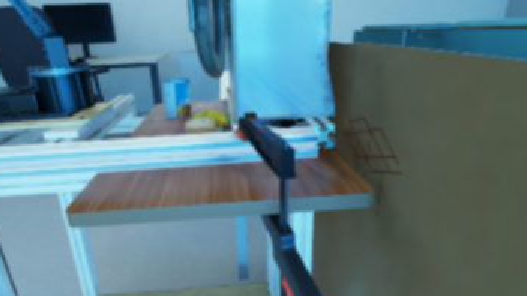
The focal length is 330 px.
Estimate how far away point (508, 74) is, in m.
0.245
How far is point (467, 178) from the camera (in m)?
0.293
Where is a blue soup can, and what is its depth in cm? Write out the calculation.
Pixel: (180, 104)
Opposite edges: (176, 78), (176, 118)
Apparent span = 118 − 78 = 40 px
Physical span ≈ 9.3 cm
Distance from the camera = focal length × physical span ÷ apparent span = 330 × 9.3 ÷ 40 = 76.7 cm
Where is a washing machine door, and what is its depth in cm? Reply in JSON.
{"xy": [201, 18], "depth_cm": 56.1}
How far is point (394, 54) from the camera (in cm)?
40.5
